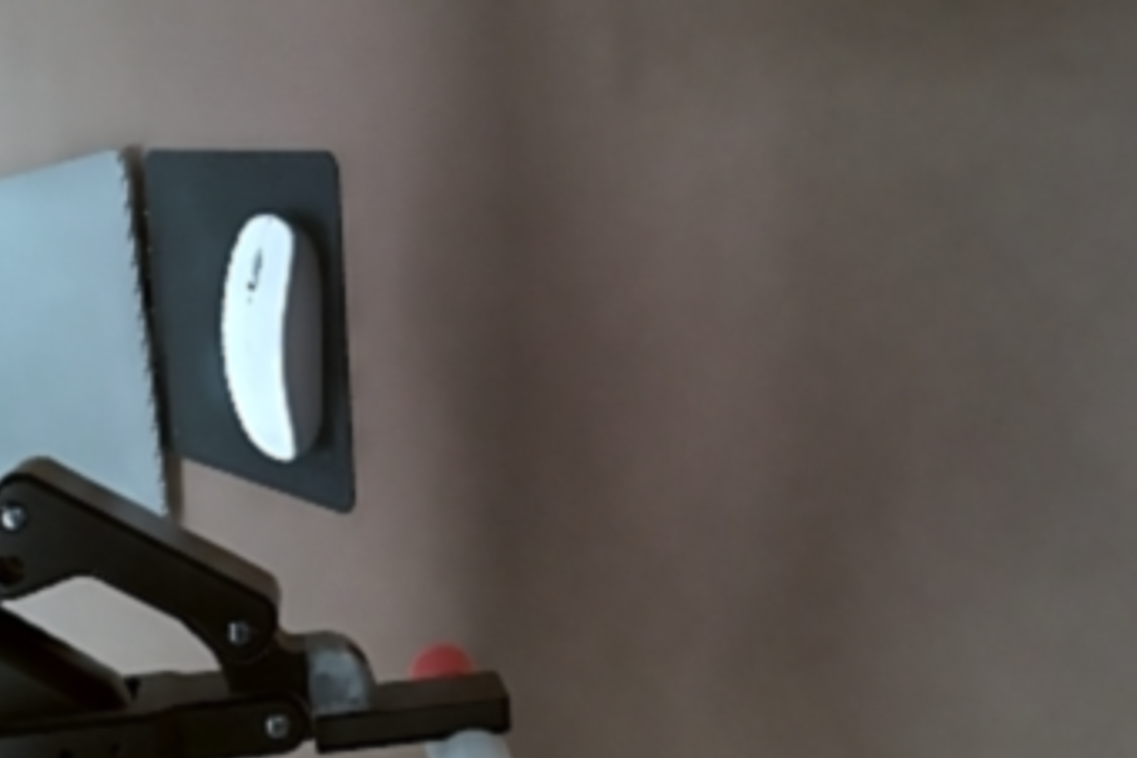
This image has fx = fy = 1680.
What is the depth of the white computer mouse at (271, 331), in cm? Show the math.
Actual size ≈ 11.1 cm
Endpoints: (271, 215), (271, 456)
Apparent size = 456 - 215 = 241 px
Depth = focal length * actual size / apparent size = 1680 * 11.1 / 241 = 77.4 cm
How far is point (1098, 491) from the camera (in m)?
0.437
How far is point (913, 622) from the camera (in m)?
0.493
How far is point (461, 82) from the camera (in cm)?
65.4
